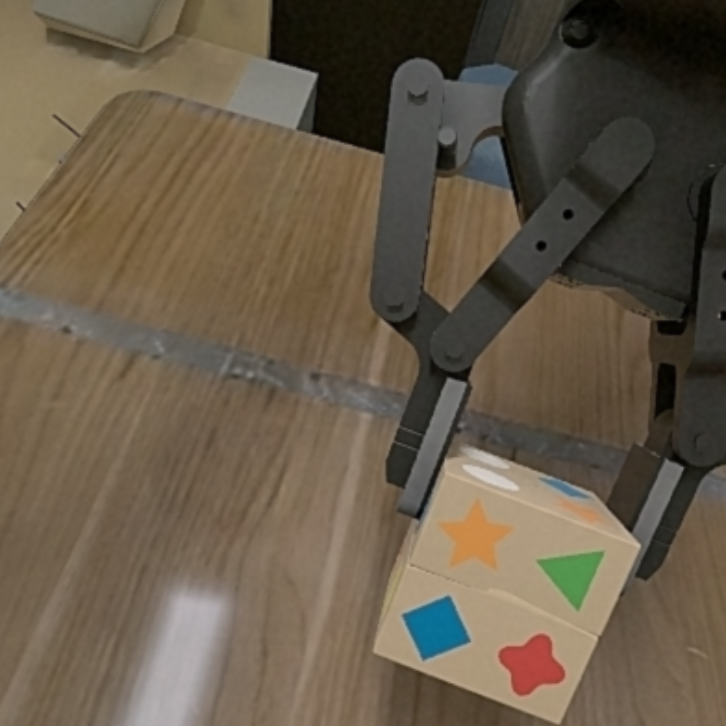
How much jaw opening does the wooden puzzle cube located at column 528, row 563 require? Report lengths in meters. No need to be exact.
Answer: 0.05 m
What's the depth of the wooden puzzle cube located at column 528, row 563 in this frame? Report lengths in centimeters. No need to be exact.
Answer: 16 cm
